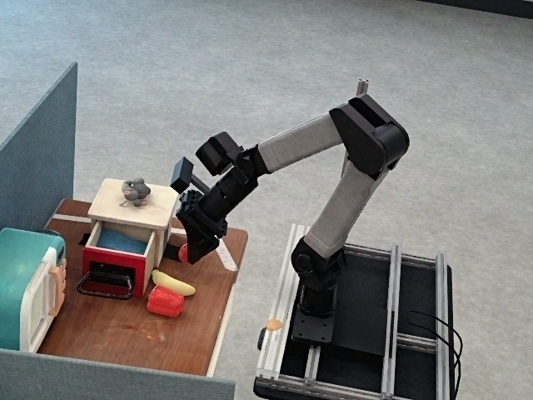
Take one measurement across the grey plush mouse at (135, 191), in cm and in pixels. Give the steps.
Physical span ≈ 5.8 cm
Opposite edges: (134, 206), (137, 177)
Apparent span = sqrt((137 - 134)^2 + (206 - 177)^2) = 29 px
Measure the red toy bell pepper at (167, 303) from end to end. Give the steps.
Physical span ≈ 6.6 cm
Opposite edges: (149, 295), (181, 310)
Apparent span = sqrt((181 - 149)^2 + (310 - 295)^2) = 35 px
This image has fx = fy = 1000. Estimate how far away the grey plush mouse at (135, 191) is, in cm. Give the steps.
Depth = focal length * physical span / apparent span = 1000 * 5.8 / 29 = 200.0 cm
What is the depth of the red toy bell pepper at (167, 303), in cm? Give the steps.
Depth = focal length * physical span / apparent span = 1000 * 6.6 / 35 = 188.6 cm
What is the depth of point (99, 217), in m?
1.890
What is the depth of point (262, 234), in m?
3.388
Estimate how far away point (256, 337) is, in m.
2.891
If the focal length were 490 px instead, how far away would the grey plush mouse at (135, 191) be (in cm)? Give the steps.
Depth = focal length * physical span / apparent span = 490 * 5.8 / 29 = 98.0 cm
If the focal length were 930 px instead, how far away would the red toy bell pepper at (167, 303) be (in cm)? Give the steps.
Depth = focal length * physical span / apparent span = 930 * 6.6 / 35 = 175.4 cm
